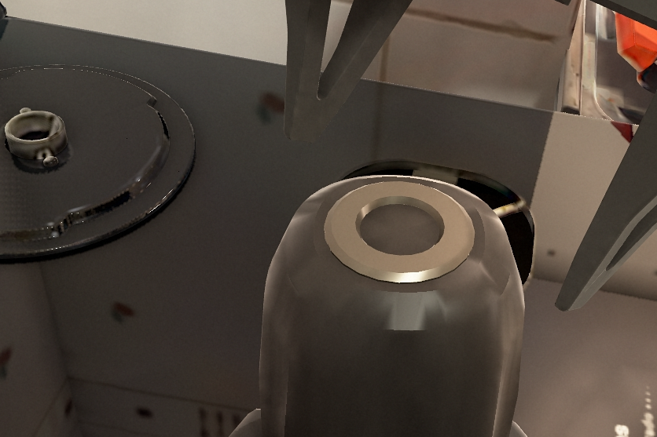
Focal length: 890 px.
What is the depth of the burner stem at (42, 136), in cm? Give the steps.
Physical size ~ 3.1 cm
Edge pixels: (6, 124), (65, 145)
Size in pixels = sqrt((65 - 6)**2 + (145 - 124)**2) = 63 px
Depth = focal length * physical size / size in pixels = 890 * 3.1 / 63 = 43.8 cm
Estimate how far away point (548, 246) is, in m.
0.455
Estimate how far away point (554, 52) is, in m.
0.657
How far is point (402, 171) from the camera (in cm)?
59.0
